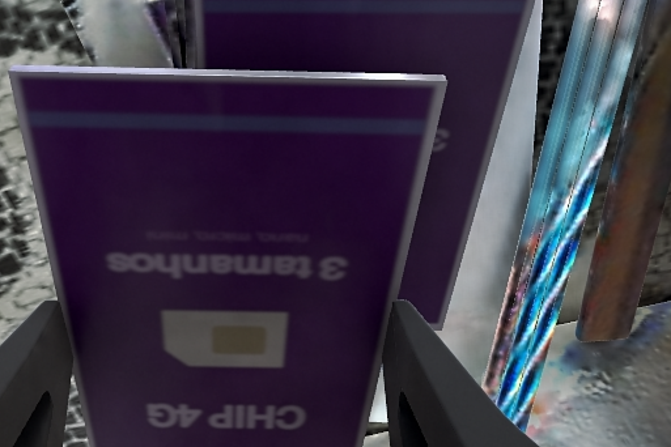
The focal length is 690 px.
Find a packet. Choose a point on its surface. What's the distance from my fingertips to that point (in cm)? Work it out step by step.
Where the fingertips would meet: pixel (227, 323), depth ≈ 12.2 cm
Packet: pixel (266, 275), depth ≈ 11.2 cm
Forward = object depth − fingertip depth = 11.2 − 12.2 = -1.0 cm
Right of the fingertips ≈ 0.7 cm
Down from the fingertips ≈ -1.0 cm
Distance = √(forward² + right² + down²) = √((-1.0)² + 0.7² + (-1.0)²) = 1.6 cm
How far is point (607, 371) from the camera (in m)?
0.19
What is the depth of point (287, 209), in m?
0.10
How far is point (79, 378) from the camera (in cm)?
13.0
